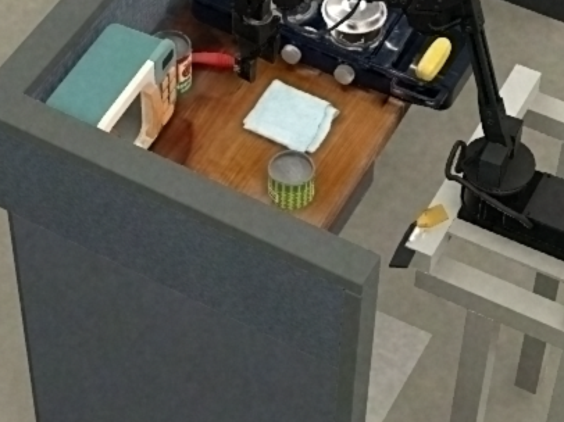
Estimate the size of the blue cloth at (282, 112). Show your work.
True size ≈ 11.4 cm
Edge pixels: (257, 101), (326, 133)
Size in the image = √((326 − 257)² + (133 − 101)²) = 76 px
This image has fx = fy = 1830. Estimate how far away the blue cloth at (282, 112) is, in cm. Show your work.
Depth = focal length × true size / size in the image = 1830 × 11.4 / 76 = 274.5 cm
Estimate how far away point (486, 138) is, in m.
2.436
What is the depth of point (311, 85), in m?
2.687
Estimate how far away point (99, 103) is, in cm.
244.6
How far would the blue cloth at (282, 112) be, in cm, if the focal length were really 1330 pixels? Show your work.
Depth = focal length × true size / size in the image = 1330 × 11.4 / 76 = 199.5 cm
